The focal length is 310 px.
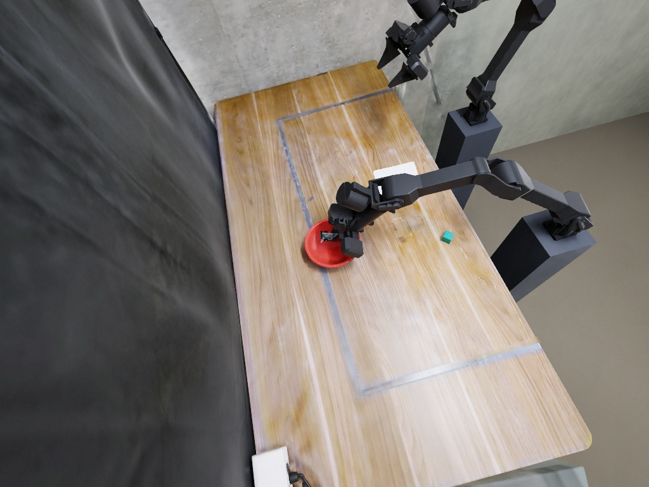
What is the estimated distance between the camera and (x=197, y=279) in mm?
705

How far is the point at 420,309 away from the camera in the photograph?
2.787 feet

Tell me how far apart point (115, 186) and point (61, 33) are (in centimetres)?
24.6

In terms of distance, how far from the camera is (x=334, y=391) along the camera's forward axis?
0.779m

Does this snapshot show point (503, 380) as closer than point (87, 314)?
No

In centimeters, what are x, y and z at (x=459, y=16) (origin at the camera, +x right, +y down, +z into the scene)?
(57.0, -95.8, 132.2)

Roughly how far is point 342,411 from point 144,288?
21.31 inches

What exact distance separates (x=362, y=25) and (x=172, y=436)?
57.42 inches

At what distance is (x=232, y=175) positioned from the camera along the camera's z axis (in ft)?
3.822

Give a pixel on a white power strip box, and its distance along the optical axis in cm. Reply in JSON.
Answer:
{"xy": [265, 468], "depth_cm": 68.2}

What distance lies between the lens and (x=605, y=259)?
5.652 feet

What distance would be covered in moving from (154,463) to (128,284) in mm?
225

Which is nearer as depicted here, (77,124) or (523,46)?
(77,124)

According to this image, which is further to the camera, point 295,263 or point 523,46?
point 523,46

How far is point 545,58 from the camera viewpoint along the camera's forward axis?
1602mm

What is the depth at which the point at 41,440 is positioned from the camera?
0.247 metres

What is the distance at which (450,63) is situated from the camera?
150.0 cm

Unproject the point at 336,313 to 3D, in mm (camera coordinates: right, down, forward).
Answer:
(33, 195, 872)
